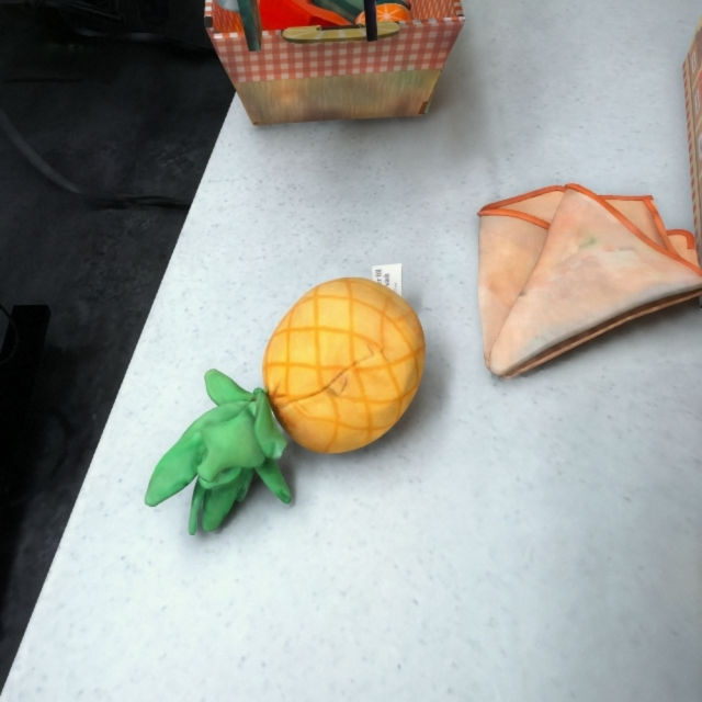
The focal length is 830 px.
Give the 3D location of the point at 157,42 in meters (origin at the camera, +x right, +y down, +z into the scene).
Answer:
(-0.524, -0.835, 2.253)

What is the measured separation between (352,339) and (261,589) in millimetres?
138

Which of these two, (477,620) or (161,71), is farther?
(161,71)

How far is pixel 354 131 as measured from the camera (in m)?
0.663

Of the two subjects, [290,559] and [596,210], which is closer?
[290,559]

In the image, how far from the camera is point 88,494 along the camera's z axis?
1.524 feet

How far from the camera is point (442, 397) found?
50.6 centimetres

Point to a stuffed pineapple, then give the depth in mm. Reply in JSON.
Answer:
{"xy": [358, 326], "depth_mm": 433}

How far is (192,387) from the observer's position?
50.9cm

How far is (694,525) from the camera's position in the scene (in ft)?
1.495

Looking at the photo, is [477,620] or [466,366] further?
[466,366]

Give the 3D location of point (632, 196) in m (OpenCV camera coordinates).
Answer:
(0.200, -0.110, 0.592)

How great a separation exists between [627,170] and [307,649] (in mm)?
431

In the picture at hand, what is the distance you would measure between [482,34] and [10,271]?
1318 millimetres

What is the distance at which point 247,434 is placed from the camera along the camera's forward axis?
0.423m

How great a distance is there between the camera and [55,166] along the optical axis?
6.448 ft

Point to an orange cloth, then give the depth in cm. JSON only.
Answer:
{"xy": [543, 262], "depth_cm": 54.8}

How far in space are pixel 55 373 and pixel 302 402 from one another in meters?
1.288

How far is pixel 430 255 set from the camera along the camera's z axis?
58.0 cm
